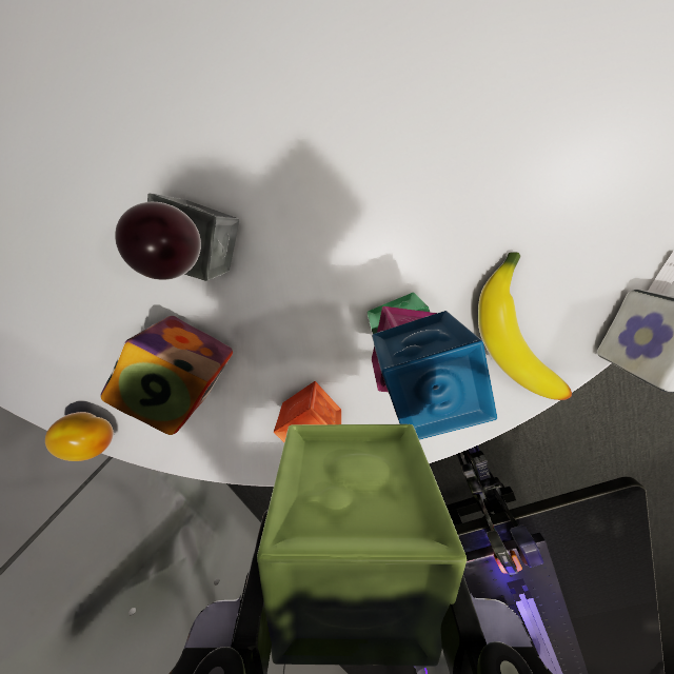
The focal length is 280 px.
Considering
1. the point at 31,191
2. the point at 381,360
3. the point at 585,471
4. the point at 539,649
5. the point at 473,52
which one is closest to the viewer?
the point at 381,360

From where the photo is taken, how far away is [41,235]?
28.0 centimetres

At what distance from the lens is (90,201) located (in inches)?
10.56

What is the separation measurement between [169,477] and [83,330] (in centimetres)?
108.0

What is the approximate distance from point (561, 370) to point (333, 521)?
1.195 feet

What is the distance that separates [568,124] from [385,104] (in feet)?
0.516

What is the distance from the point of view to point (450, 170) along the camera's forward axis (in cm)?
25.6

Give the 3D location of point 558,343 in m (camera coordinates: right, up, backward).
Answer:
(0.251, -0.008, -0.320)

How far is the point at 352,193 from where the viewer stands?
26.4 cm

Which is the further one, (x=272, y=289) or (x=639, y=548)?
(x=639, y=548)

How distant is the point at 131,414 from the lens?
0.264 meters

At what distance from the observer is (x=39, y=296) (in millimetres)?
304

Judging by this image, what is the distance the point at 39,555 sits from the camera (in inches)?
28.61

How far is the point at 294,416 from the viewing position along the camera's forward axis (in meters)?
0.309

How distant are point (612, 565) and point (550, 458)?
3.649 ft

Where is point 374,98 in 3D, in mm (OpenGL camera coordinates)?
(31, 199, -236)

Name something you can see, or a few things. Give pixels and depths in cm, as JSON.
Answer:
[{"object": "olive green block", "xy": [359, 518], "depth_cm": 8.5}, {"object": "blue block", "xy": [431, 395], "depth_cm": 15.9}, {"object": "yellow banana", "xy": [497, 306], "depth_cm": 27.2}, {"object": "dark red ball", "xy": [143, 235], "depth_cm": 18.1}]

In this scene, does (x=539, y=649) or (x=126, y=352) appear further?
(x=539, y=649)
